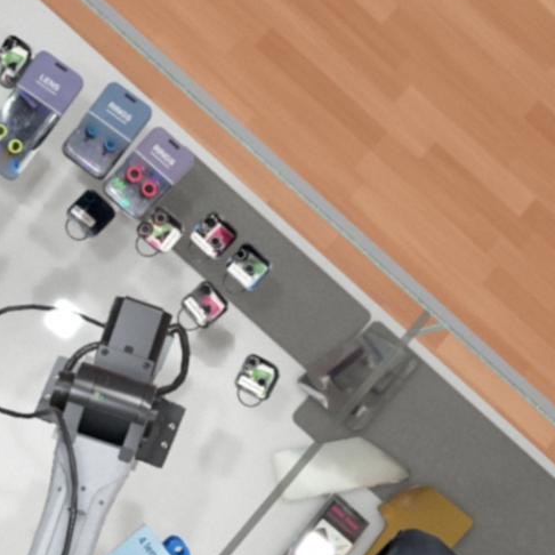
closer to viewer the spot at pixel (175,409) vs the spot at pixel (112,381) ... The spot at pixel (112,381)
farther from viewpoint the spot at pixel (234,268) vs the spot at pixel (110,449) ... The spot at pixel (234,268)
est. distance the spot at pixel (11,107) to the spot at pixel (112,381) ... 498 millimetres
farther from camera (the spot at pixel (56,366) vs the spot at pixel (11,107)) ... The spot at pixel (11,107)
the spot at pixel (47,107) depth value ... 1147 millimetres
straight-line distance the spot at pixel (234,268) to the spot at pixel (110,449) ... 437 millimetres
range the spot at pixel (175,409) to the spot at pixel (56,366) ... 128 millimetres
